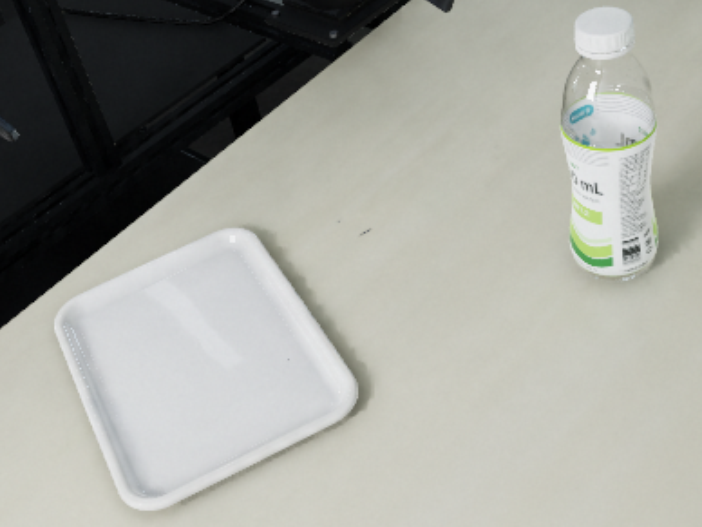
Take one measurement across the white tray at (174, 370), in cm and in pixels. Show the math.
Real span ≈ 19.6 cm
Opposite edges: (88, 418), (307, 308)
Span in the image = √((307 - 88)² + (418 - 308)²) = 245 px
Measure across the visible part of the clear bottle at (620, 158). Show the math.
Real span ≈ 5.9 cm
Opposite edges: (568, 160), (651, 158)
Span in the image = √((651 - 568)² + (160 - 158)²) = 83 px
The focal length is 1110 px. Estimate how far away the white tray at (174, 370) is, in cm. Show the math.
Distance = focal length · real span / span in the image = 1110 · 19.6 / 245 = 88.8 cm
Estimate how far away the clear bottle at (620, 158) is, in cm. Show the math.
Distance = focal length · real span / span in the image = 1110 · 5.9 / 83 = 78.9 cm
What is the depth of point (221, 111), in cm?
125.2
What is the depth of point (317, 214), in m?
1.03
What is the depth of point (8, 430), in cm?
90.3
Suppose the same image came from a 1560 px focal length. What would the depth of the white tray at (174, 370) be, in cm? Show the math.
Distance = focal length · real span / span in the image = 1560 · 19.6 / 245 = 124.8 cm
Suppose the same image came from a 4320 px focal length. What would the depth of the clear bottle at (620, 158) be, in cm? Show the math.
Distance = focal length · real span / span in the image = 4320 · 5.9 / 83 = 307.1 cm
